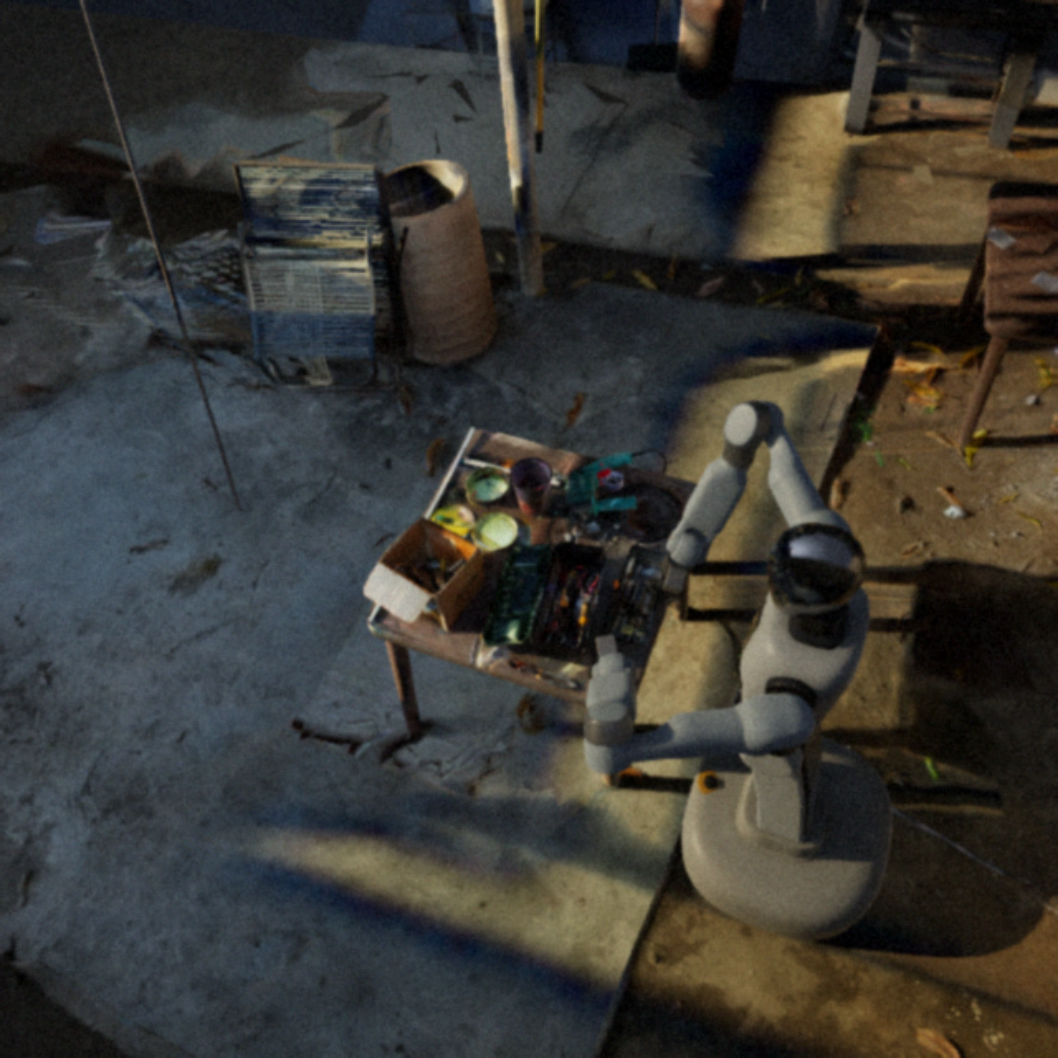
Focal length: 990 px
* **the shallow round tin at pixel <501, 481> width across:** 0.14 metres
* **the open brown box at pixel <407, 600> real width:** 0.27 metres
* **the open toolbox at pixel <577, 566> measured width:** 0.28 metres
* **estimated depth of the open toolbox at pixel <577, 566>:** 2.77 metres
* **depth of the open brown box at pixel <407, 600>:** 2.55 metres
